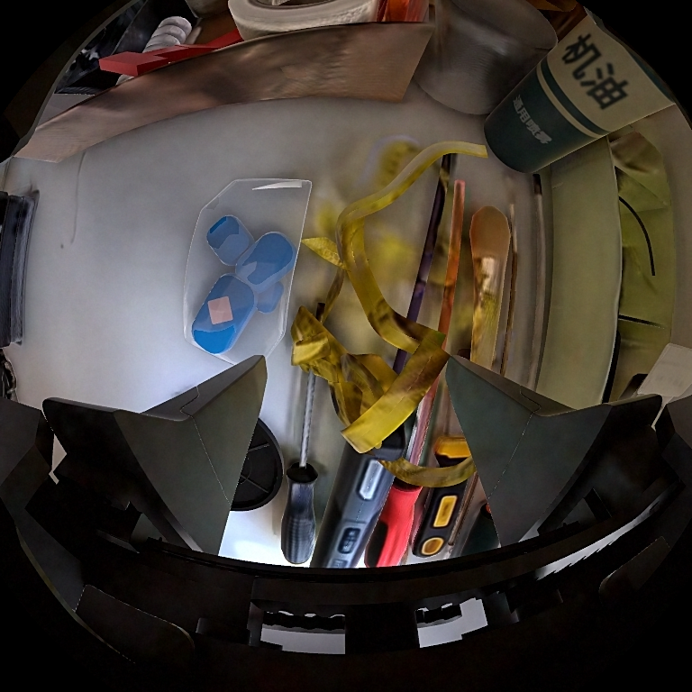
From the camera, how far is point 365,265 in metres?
0.122

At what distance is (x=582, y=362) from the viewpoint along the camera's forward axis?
4.82 inches

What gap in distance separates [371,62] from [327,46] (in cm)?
2.6

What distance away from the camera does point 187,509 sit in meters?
0.053

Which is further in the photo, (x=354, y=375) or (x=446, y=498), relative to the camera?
(x=446, y=498)

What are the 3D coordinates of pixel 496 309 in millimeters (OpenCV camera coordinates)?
(79, -19, 136)

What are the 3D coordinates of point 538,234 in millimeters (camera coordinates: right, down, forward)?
(119, -69, 140)

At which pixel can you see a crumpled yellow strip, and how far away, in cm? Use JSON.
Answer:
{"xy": [369, 420], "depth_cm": 10.2}

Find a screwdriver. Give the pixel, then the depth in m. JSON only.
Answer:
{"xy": [302, 528], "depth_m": 0.159}

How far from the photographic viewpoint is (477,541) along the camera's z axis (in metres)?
0.169

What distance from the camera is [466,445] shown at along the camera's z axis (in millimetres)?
161

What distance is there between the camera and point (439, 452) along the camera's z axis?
162 mm

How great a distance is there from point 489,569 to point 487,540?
202mm

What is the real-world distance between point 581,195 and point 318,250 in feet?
0.532

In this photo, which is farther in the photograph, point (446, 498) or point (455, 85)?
point (446, 498)

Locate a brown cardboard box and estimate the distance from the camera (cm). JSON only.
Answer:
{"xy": [355, 71], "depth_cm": 9.8}

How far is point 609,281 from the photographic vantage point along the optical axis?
0.100 metres

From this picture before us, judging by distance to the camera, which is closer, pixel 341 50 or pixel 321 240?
pixel 341 50

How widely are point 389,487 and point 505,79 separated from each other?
23.6cm

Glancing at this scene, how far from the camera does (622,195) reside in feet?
0.346
